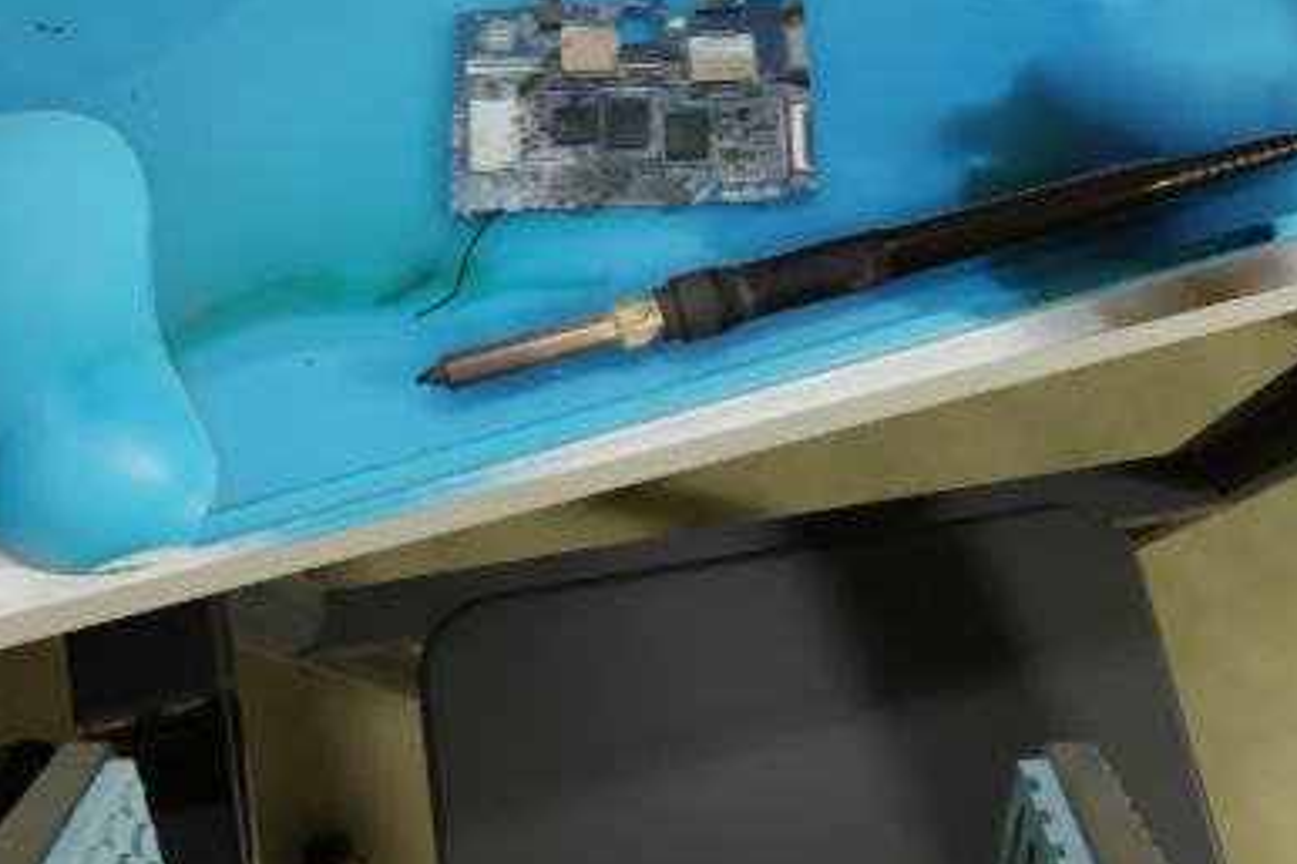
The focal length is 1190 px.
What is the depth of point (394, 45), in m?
0.319
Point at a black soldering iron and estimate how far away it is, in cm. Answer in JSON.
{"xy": [798, 270], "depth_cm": 28.3}
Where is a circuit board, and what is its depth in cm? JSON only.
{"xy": [717, 102], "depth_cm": 30.9}
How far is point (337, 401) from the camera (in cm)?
29.0
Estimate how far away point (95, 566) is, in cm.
27.5
